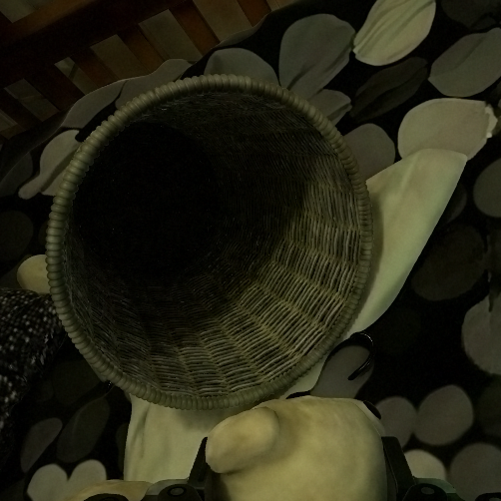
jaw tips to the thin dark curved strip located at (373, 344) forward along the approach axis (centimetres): 31.4
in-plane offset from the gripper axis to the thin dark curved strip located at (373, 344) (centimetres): right: 7.5, down: 4.8
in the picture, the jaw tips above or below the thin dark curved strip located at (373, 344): below
